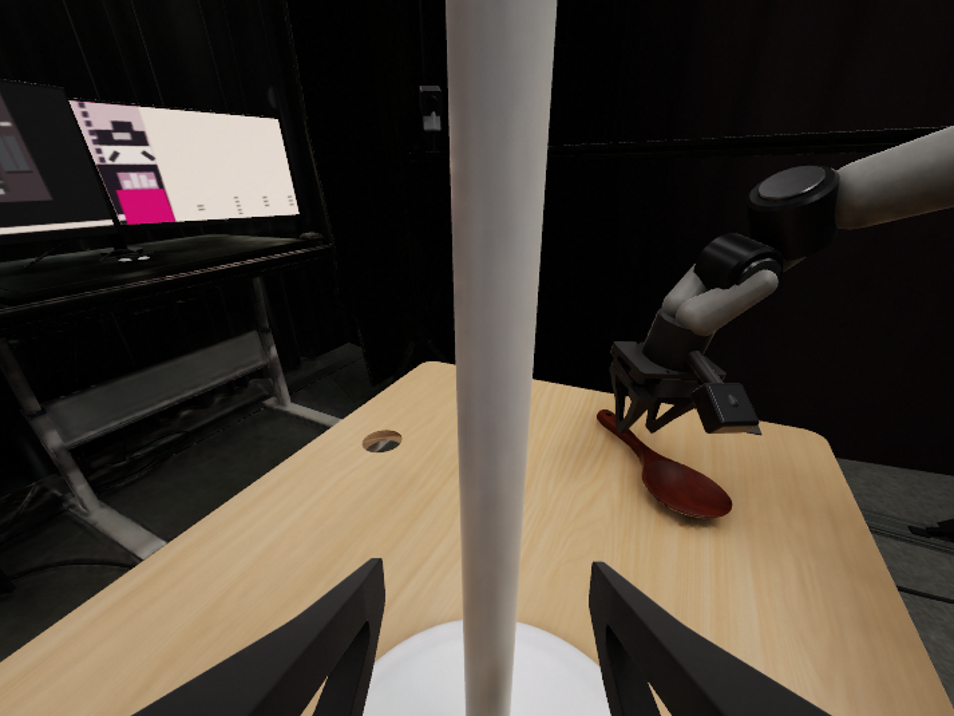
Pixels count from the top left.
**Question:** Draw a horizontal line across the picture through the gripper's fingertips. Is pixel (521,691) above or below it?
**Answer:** Below

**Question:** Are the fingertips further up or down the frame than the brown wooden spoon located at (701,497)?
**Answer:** Down

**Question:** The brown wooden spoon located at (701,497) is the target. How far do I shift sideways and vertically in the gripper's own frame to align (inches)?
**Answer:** right 8.7, then down 6.0

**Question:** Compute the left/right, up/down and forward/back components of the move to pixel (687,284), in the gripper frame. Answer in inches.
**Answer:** right 7.8, then up 2.2, then forward 13.2

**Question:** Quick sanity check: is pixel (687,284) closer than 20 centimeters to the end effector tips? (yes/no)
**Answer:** No

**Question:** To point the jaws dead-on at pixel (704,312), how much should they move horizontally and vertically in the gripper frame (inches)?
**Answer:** right 7.9, then up 1.2

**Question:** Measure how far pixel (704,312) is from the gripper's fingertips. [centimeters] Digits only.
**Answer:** 36.3

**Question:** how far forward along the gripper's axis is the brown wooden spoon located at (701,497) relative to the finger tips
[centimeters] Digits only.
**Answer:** 28.6

